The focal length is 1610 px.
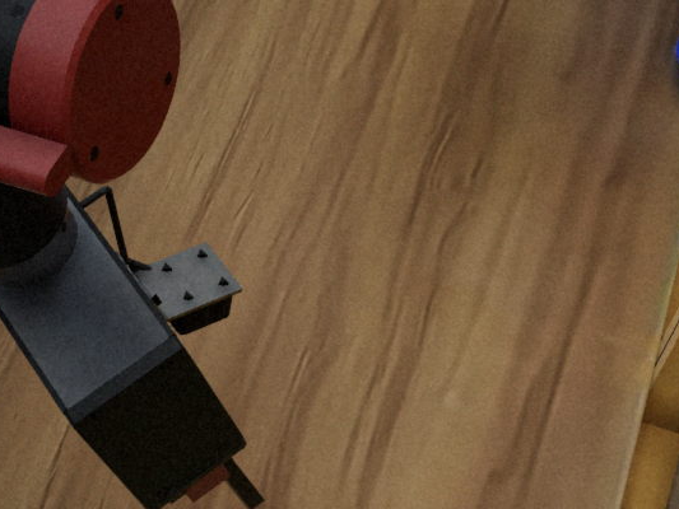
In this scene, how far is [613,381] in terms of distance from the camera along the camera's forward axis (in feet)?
3.182

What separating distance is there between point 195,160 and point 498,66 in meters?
0.223

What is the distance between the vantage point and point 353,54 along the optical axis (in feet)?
3.584

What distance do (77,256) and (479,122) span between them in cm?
56.6

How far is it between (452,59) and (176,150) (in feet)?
0.672

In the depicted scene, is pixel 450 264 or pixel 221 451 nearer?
pixel 221 451

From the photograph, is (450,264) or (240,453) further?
(450,264)

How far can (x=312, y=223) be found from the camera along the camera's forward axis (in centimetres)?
101.2

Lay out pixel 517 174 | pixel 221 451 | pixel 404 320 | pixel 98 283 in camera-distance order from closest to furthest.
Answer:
1. pixel 98 283
2. pixel 221 451
3. pixel 404 320
4. pixel 517 174

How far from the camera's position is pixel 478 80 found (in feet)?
3.577

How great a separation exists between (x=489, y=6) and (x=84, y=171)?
0.768 m

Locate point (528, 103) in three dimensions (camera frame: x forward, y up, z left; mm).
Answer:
(1084, 102, -127)

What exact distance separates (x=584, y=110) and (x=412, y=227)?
0.521 feet

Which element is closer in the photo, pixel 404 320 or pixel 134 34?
pixel 134 34

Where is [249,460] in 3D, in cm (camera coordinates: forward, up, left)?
(91.7, -11.7, 5.1)

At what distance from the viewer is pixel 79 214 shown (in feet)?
1.803

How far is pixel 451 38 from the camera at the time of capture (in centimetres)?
110.9

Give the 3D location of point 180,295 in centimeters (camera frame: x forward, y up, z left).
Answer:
(61.7, -1.6, 6.1)

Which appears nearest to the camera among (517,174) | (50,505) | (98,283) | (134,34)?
(134,34)

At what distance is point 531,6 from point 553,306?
0.814 feet

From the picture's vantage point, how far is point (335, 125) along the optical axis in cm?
105.7

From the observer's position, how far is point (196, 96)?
105.9 centimetres

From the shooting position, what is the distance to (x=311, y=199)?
102.2 cm
